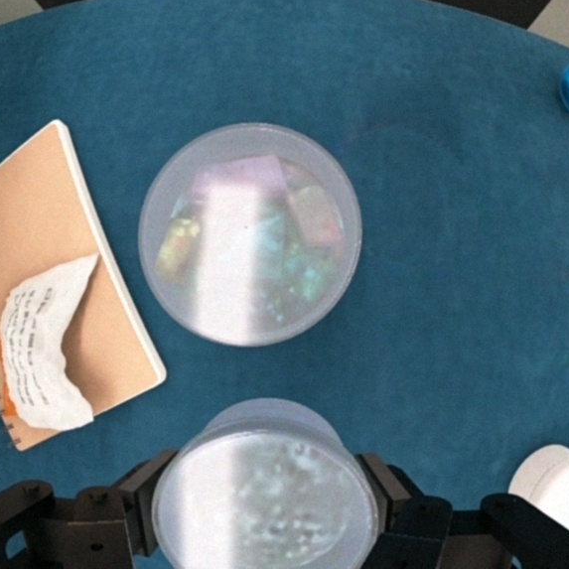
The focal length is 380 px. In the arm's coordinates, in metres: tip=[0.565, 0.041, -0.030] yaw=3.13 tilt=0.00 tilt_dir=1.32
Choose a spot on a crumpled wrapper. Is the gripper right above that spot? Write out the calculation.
Crumpled wrapper: pixel (44, 304)
Where the gripper would land: (271, 468)
Gap right in the picture ≈ -0.147 m
Gap up in the picture ≈ 0.059 m
Picture right, in the arm's axes = (cos(yaw), sin(yaw)) = (cos(3.13), sin(3.13)) = (-1.000, 0.012)
Picture up, in the arm's axes = (-sin(yaw), cos(yaw)) = (-0.012, -1.000)
Move = gap right · picture right + gap up · picture up = -0.147 · (-1.000, 0.012) + 0.059 · (-0.012, -1.000) = (0.146, -0.061) m
Goal = tip + move = (0.565, 0.041) + (0.146, -0.061) = (0.711, -0.020) m
Length of the move = √(0.146² + (-0.061)²) = 0.158 m
Lined up (within 0.02 m)? 0.158 ≥ 0.02, so no
